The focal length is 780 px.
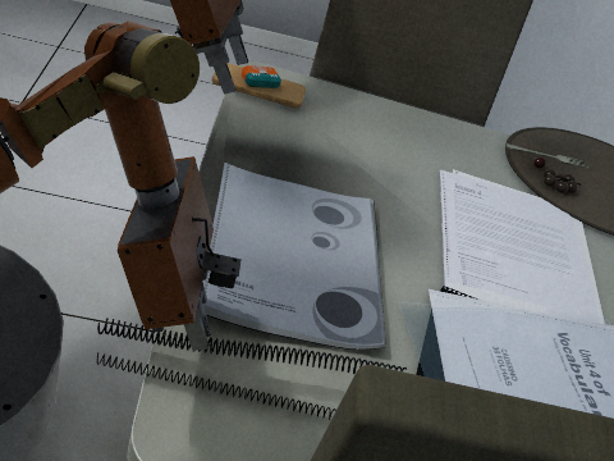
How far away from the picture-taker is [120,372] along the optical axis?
67.54 inches

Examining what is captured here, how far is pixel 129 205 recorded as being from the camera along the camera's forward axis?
7.219 feet

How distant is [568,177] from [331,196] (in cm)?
44.5

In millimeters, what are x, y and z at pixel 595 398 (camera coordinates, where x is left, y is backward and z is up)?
(-320, -870, -187)

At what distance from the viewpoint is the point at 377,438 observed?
1.573 ft

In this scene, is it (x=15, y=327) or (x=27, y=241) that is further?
(x=27, y=241)

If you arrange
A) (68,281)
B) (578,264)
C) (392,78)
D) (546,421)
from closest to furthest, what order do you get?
(546,421) → (578,264) → (392,78) → (68,281)

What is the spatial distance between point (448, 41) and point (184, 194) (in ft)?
2.715

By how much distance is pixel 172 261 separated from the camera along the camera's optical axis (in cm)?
62.5

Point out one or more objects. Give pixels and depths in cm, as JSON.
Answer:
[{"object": "metal fork", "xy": [562, 160], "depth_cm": 135.7}, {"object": "translucent plastic sheet", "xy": [415, 319], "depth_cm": 91.5}]

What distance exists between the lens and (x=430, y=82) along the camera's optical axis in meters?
1.405

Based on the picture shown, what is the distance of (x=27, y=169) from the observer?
7.247 feet

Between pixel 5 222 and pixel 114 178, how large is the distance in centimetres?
37.2

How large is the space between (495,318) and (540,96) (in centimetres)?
163.9

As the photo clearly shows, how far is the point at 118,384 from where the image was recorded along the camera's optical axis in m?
1.686

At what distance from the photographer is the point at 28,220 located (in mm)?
2036

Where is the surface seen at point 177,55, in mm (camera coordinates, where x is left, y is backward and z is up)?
(92, -554, 124)

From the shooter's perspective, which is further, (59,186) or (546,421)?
(59,186)
